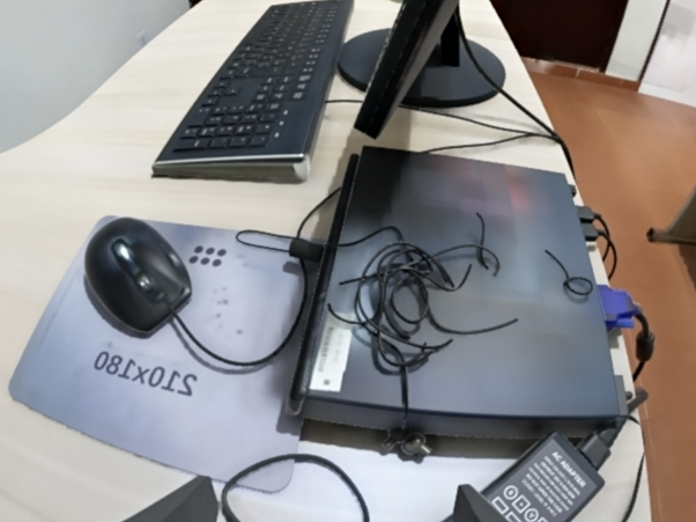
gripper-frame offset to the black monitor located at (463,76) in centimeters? right by 12.1 / up by 17.4 / forward by 39.7
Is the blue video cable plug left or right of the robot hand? right
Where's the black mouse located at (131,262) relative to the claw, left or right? left
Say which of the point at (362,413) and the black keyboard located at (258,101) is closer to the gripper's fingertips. point at (362,413)
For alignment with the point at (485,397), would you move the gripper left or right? right
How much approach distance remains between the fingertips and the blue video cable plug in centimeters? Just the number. 14.6
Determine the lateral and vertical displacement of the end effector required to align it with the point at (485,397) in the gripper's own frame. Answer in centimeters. right by 6.8 / down by 3.3
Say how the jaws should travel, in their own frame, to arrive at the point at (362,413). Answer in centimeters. right by 0.7 / down by 4.1 / forward by 9.6
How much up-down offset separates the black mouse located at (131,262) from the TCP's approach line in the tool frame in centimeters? up by 1.9
